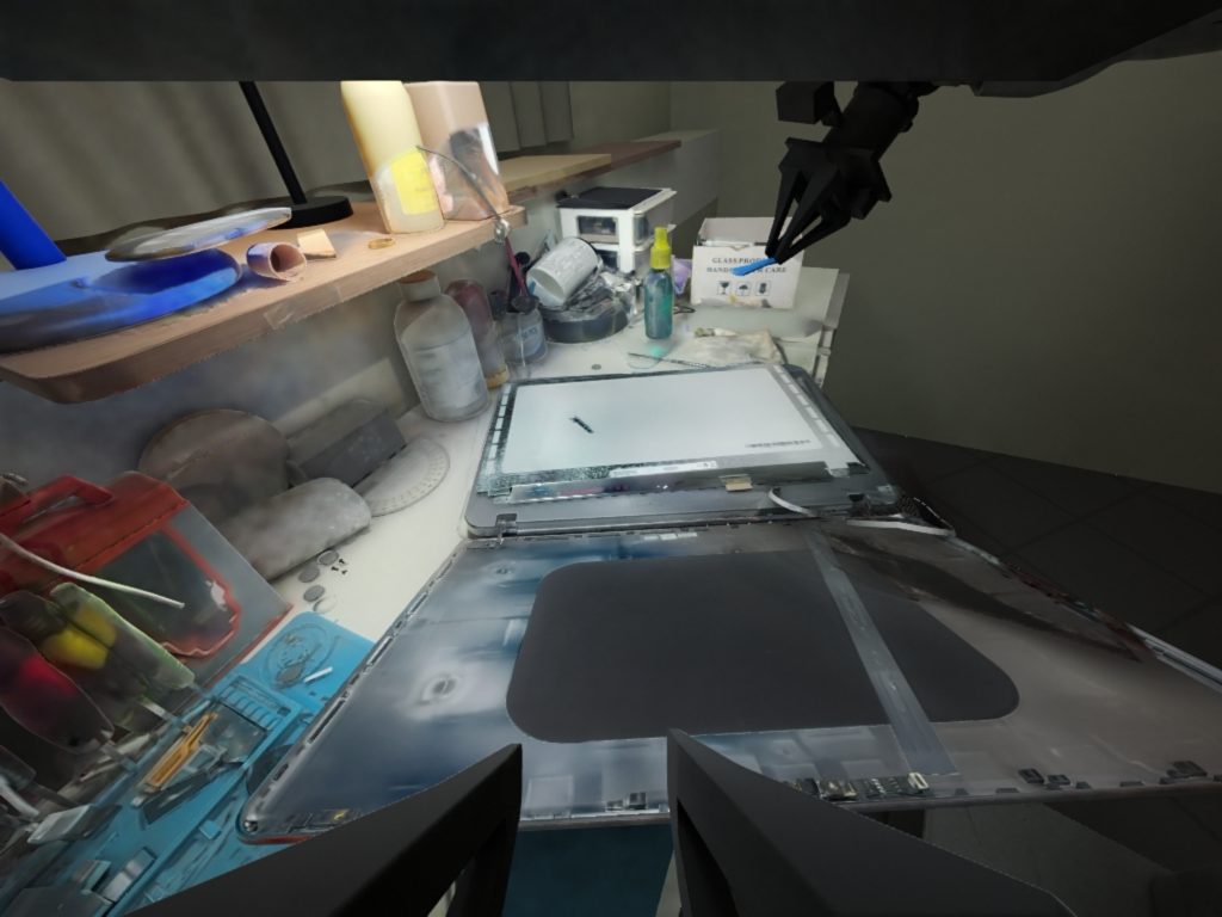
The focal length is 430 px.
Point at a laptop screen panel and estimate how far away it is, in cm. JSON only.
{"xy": [752, 438], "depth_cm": 43.6}
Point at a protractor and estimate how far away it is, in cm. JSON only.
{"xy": [378, 488], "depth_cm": 43.8}
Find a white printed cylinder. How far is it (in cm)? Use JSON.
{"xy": [584, 260], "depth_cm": 65.7}
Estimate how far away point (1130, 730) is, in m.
0.160
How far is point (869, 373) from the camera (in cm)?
174.5
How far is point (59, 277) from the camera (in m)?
0.238
